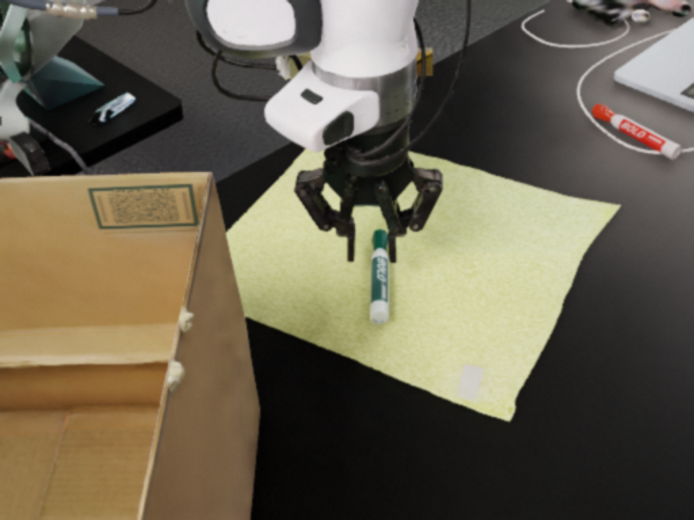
[request] Give me the depth of the green marker at (378,275).
[reply] 85.5 cm
[request] Which sits in front relative to the camera, the surface at (54,404) or the red marker at (633,127)?
[reply] the surface at (54,404)
[request] Depth reading at the surface at (354,73)?
[reply] 66.7 cm
[request] How far is the surface at (217,210) from me, looking through this camera?
[reply] 59.7 cm
